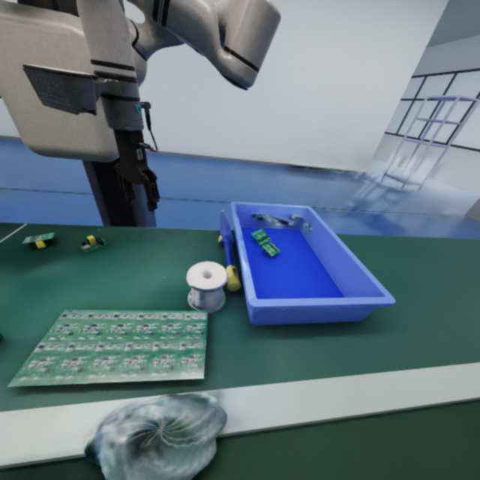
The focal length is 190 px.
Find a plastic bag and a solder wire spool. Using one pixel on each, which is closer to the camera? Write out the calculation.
Plastic bag: at (152, 426), depth ≈ 20.4 cm
Solder wire spool: at (199, 280), depth ≈ 32.2 cm
Depths: 20.4 < 32.2
Answer: plastic bag
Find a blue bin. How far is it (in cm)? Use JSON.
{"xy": [316, 256], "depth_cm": 51.5}
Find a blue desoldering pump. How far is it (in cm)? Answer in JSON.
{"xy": [232, 281], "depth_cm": 36.4}
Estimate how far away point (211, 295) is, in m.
0.325
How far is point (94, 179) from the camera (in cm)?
67.7
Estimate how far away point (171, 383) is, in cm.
25.4
